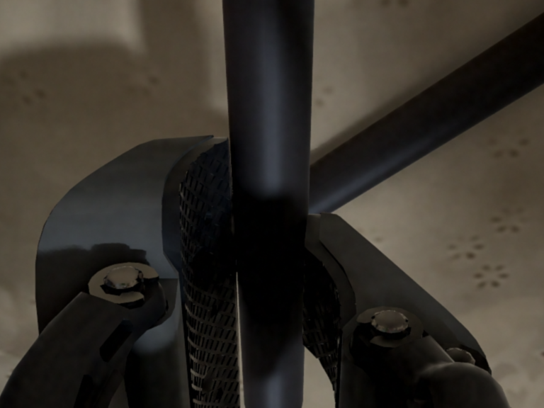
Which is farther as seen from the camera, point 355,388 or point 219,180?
point 219,180

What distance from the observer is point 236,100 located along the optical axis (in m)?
0.13

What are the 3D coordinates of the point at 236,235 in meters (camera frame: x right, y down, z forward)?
(-0.006, 0.006, 0.151)

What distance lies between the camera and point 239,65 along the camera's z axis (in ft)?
0.41

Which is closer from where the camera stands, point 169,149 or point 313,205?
point 169,149

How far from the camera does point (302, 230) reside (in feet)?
0.49

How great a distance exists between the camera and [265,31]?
4.63 inches

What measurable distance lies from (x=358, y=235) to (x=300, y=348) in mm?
41

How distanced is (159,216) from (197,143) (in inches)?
0.69

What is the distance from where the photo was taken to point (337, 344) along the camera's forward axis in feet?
0.42

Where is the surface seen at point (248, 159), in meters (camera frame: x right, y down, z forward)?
(-0.004, -0.007, 0.135)

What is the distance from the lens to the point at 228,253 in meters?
0.14

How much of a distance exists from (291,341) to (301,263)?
0.02 metres

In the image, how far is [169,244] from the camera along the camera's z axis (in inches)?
4.45

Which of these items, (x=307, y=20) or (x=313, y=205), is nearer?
(x=307, y=20)

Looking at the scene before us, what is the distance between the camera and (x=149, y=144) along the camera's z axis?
0.415ft

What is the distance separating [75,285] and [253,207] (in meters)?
0.04
